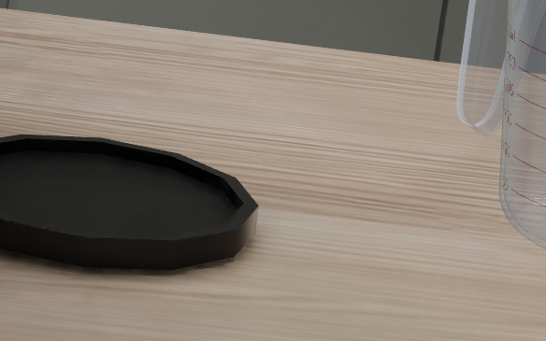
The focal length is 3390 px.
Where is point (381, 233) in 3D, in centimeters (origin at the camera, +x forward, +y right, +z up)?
(104.8, 3.4, -1.9)

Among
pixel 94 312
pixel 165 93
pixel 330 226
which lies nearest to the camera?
pixel 94 312

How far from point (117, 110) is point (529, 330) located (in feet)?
0.694

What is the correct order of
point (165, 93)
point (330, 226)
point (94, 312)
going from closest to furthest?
point (94, 312) < point (330, 226) < point (165, 93)

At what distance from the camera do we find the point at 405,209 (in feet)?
3.522

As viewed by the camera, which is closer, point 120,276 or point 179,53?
point 120,276

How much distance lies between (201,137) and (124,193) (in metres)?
0.093

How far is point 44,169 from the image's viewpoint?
104.2cm

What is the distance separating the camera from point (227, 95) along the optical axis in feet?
3.841

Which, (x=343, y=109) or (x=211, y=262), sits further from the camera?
(x=343, y=109)

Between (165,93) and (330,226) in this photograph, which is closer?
(330,226)

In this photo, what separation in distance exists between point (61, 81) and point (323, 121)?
9.1 centimetres

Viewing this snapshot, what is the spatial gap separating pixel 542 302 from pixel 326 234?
75mm

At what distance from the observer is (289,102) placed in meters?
1.173

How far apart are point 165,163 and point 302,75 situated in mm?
158

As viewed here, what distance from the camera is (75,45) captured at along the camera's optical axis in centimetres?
120.6

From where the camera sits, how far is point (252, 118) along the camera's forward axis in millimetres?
1149

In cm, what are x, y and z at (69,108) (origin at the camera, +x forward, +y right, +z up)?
(113.0, -6.8, 2.1)

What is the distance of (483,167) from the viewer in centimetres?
112.9

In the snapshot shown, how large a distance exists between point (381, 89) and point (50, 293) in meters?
0.277

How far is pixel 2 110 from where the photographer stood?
44.02 inches

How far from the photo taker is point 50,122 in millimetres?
1112

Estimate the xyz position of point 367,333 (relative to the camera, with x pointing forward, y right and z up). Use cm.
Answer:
(95.9, 2.7, -4.6)
